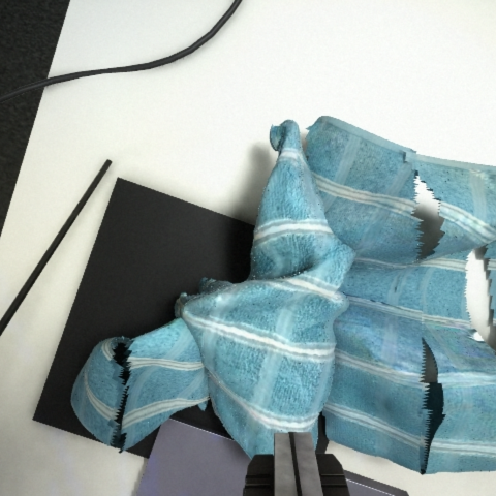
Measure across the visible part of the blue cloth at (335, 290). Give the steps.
Actual size ≈ 27.4 cm
Endpoints: (325, 432), (347, 123)
Size in pixels = √((347 - 325)² + (432 - 123)²) = 310 px
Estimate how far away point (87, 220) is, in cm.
38.9
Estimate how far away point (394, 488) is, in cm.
39.9
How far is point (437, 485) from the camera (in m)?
0.403
